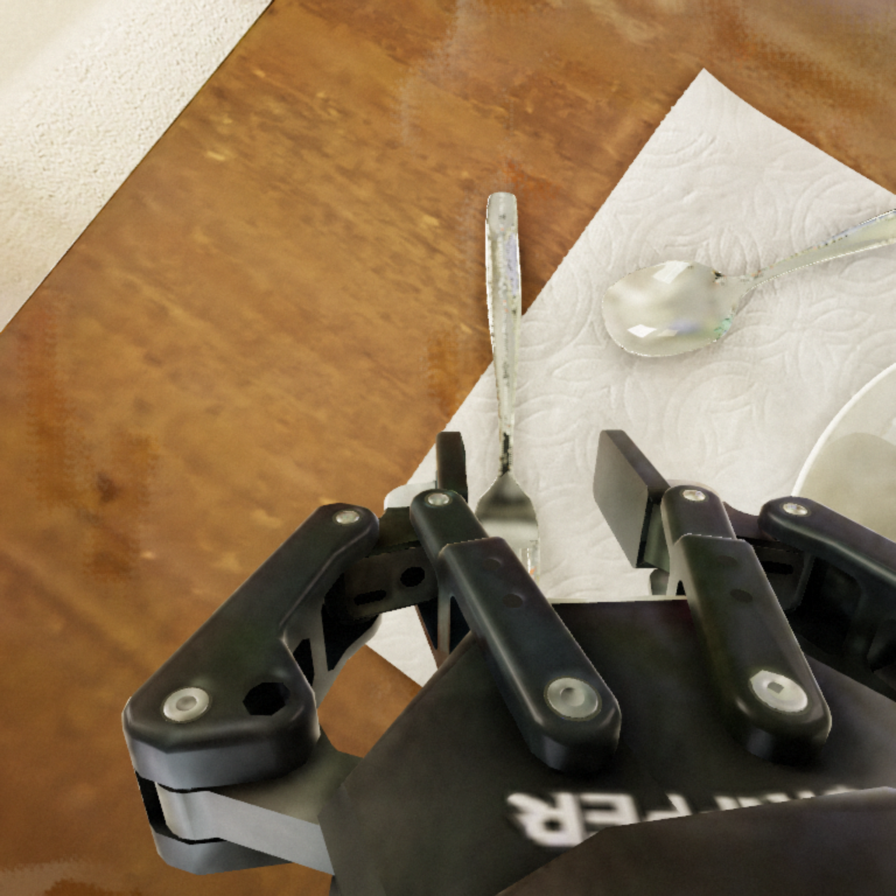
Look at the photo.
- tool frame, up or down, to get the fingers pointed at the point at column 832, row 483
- Down.
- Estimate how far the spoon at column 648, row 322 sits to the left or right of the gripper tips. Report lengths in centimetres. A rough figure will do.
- Right by 6 centimetres.
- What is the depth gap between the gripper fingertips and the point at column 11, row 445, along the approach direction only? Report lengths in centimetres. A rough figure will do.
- 7 centimetres.
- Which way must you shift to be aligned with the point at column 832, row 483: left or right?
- Right.
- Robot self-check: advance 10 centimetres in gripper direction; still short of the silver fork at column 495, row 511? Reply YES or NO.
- NO.
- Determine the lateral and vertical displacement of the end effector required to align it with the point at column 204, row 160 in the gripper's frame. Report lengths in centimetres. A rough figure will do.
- Left by 12 centimetres and up by 8 centimetres.
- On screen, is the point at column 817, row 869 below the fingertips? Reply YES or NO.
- YES.
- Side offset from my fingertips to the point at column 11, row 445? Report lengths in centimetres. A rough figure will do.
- Left by 20 centimetres.
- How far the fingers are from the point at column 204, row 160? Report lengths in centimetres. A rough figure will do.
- 20 centimetres.
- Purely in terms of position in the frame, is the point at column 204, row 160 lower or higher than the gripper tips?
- Higher.
